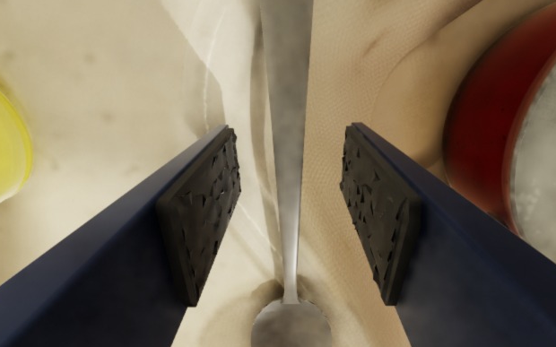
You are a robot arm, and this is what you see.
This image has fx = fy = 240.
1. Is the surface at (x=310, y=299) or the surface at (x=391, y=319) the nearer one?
surface at (x=310, y=299)
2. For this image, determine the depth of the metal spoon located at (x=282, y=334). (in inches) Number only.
5.0
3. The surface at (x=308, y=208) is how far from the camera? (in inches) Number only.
5.3
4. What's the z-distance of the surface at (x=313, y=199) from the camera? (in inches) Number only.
5.6
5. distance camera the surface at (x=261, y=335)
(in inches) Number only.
4.8
